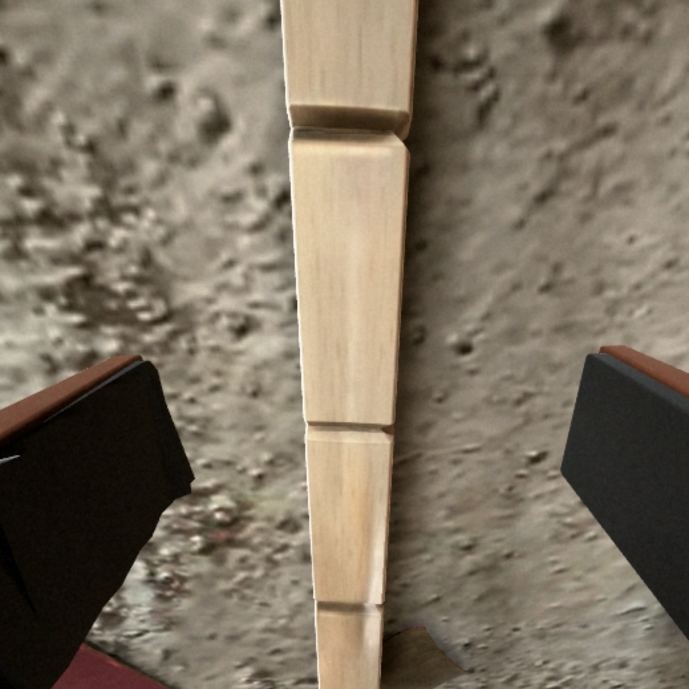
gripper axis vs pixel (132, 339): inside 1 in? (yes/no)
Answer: No.
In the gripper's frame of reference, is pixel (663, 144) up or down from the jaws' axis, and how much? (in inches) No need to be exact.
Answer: In the tool frame, the vertical correction needed to align with pixel (663, 144) is 2 in up.
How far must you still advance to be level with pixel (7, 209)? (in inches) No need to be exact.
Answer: It's 2 in.
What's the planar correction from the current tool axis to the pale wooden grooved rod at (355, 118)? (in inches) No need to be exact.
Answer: About 0 in to the left and 2 in up.
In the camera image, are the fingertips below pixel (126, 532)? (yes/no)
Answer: No.
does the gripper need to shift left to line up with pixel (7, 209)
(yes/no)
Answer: Yes.
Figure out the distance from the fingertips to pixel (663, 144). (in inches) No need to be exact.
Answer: Roughly 4 in.
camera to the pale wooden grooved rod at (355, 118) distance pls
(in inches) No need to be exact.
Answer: Approximately 3 in.
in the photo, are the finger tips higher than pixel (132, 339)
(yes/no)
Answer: No.
